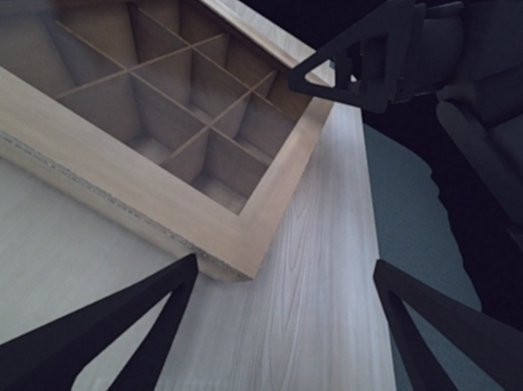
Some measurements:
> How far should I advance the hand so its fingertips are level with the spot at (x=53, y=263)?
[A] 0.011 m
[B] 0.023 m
[A]
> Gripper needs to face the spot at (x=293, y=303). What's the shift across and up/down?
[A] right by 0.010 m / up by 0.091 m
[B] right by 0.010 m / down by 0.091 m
[B]
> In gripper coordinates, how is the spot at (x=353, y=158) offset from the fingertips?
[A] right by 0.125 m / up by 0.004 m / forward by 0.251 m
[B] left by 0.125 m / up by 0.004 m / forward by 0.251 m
[A]
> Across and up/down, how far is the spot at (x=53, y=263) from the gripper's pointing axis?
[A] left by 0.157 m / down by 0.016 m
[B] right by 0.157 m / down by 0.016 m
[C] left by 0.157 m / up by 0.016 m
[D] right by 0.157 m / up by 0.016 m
[A]
